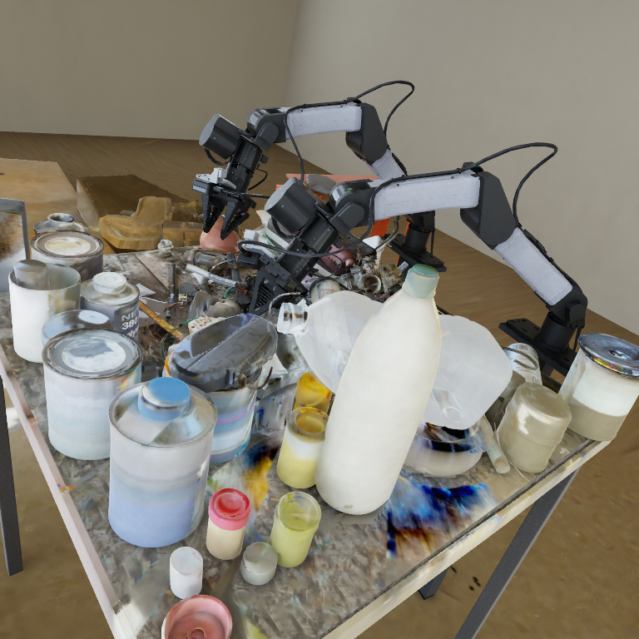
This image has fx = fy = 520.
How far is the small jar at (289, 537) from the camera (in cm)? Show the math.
Physical size ≈ 7.7 cm
Edge pixels: (280, 565), (305, 492)
Size in the image = √((305 - 280)² + (565 - 492)²) = 77 px
Depth = focal length × physical size / size in the image = 520 × 7.7 / 77 = 52.0 cm
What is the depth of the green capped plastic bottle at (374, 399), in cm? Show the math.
Physical size ≈ 9.5 cm
Edge pixels: (337, 386), (421, 416)
Size in the image = √((421 - 337)² + (416 - 386)²) = 89 px
Depth = focal length × physical size / size in the image = 520 × 9.5 / 89 = 55.5 cm
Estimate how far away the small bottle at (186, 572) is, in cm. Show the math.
Physical size ≈ 3.0 cm
Edge pixels: (169, 572), (202, 572)
Size in the image = 202 - 169 = 33 px
Depth = focal length × physical size / size in the image = 520 × 3.0 / 33 = 47.3 cm
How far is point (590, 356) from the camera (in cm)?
82.2
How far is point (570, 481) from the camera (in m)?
0.977
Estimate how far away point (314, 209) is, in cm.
84.3
